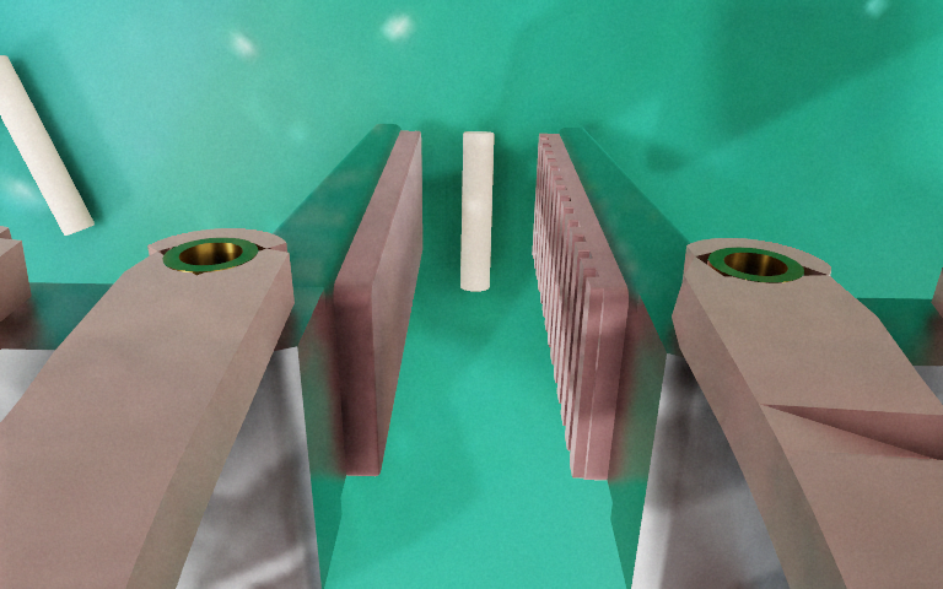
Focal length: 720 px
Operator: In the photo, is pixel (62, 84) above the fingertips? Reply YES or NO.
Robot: YES.
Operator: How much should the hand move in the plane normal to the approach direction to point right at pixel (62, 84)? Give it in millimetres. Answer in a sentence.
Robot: The in-plane displacement from the gripper axis to pixel (62, 84) amounts to 70 millimetres to the left and 14 millimetres up.
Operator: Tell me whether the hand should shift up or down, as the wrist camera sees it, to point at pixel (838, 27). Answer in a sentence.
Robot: Head up to aim at pixel (838, 27).
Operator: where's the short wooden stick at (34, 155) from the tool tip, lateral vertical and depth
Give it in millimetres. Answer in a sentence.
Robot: That's 73 millimetres to the left, 4 millimetres up and 11 millimetres forward.
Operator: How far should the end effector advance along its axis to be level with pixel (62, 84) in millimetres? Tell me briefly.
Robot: About 18 millimetres.
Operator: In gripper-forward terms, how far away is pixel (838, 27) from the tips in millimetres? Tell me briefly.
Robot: Still 21 millimetres.
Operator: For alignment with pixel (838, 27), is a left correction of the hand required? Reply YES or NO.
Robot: NO
